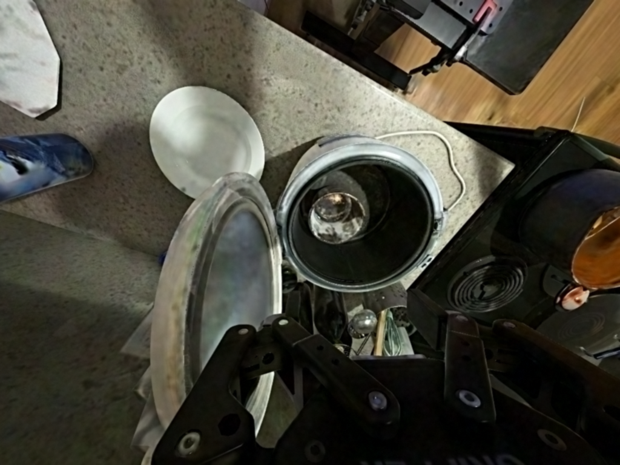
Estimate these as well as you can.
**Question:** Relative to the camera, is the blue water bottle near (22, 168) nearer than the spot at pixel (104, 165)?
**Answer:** yes

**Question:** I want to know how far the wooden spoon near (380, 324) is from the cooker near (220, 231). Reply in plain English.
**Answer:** The Euclidean distance from the wooden spoon near (380, 324) to the cooker near (220, 231) measures 46.3 centimetres.

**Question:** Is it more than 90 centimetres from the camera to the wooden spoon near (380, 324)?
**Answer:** no

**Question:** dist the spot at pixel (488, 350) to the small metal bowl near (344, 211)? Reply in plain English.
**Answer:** The segment joining the spot at pixel (488, 350) and the small metal bowl near (344, 211) has a length of 39.8 centimetres.

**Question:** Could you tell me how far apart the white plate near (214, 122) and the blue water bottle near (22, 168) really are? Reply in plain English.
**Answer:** The segment joining the white plate near (214, 122) and the blue water bottle near (22, 168) has a length of 31.8 centimetres.

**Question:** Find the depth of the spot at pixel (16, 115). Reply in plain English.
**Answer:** The distance between the lens and the spot at pixel (16, 115) is 45.2 centimetres.

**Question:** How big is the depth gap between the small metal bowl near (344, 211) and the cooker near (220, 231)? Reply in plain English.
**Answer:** With the cooker near (220, 231) set to zero depth, the small metal bowl near (344, 211) sits at 32.1 centimetres.

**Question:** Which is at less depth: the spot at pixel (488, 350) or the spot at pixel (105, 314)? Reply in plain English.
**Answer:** When the spot at pixel (488, 350) and the spot at pixel (105, 314) are compared by distance to the camera, the closer is the spot at pixel (488, 350).

